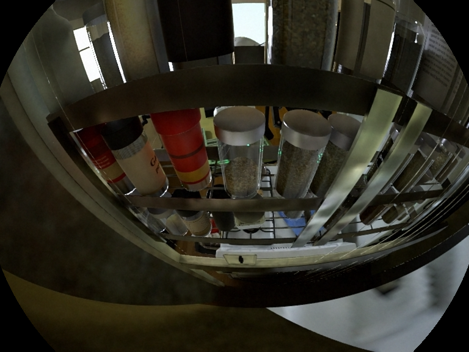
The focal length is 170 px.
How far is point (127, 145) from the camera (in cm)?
13.3
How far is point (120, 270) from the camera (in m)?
0.264
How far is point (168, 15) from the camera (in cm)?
6.3
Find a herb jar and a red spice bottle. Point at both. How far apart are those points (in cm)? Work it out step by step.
Herb jar: pixel (232, 126), depth: about 12.5 cm
Red spice bottle: pixel (178, 127), depth: about 13.1 cm
Offset in the image plane: about 4.4 cm
Depth offset = 13.1 - 12.5 = 0.6 cm
Distance = sqrt(offset in the image plane^2 + depth offset^2) = sqrt(4.4^2 + 0.6^2) = 4.4 cm
